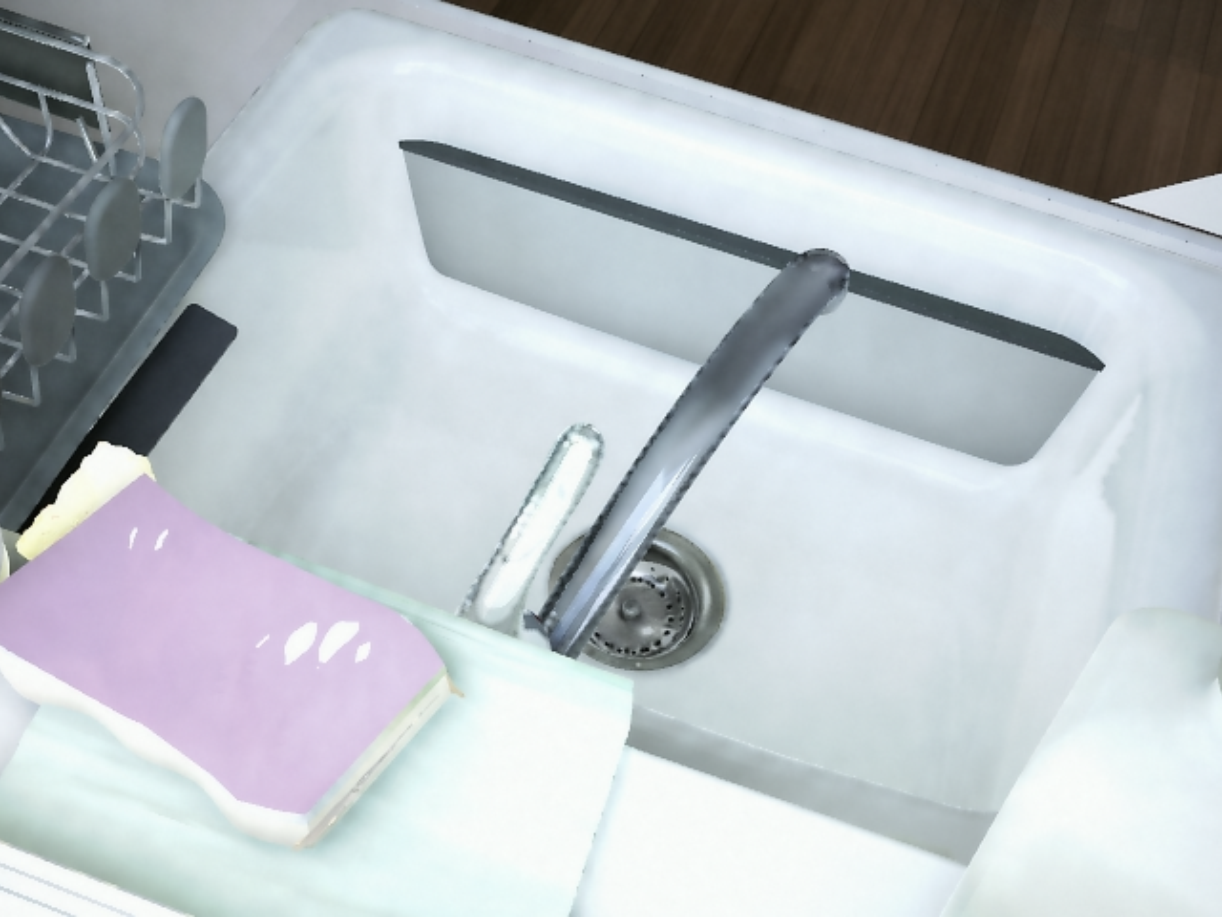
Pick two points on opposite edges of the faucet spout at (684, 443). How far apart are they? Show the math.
Actual size ≈ 2.8 cm
Opposite edges: (658, 424), (708, 461)
Size in pixels = sqrt((708 - 658)^2 + (461 - 424)^2) = 62 px
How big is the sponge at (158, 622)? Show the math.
Actual size ≈ 12.6 cm
Opposite edges: (21, 537), (387, 764)
Size in pixels = sqrt((387 - 21)^2 + (764 - 537)^2) = 431 px
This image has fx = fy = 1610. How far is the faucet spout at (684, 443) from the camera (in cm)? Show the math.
Distance from the camera = focal length * actual size / size in pixels = 1610 * 2.8 / 62 = 72.7 cm
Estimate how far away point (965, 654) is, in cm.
102.0
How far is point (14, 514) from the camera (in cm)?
75.4
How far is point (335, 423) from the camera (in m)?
1.074
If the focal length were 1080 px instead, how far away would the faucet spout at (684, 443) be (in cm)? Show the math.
Distance from the camera = focal length * actual size / size in pixels = 1080 * 2.8 / 62 = 48.8 cm
